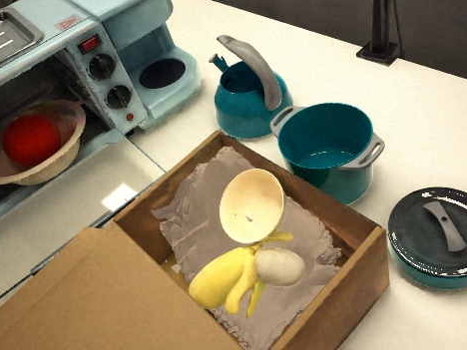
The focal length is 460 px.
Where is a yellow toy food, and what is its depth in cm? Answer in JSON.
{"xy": [231, 282], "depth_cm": 46.6}
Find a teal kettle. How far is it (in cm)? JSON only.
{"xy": [237, 104], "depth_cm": 65.6}
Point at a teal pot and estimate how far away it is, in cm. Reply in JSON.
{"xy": [308, 148], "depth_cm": 63.1}
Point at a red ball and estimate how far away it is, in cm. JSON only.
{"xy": [22, 135], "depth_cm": 62.6}
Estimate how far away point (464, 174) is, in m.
0.57
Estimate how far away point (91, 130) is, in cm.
71.6
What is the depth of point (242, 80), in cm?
74.1
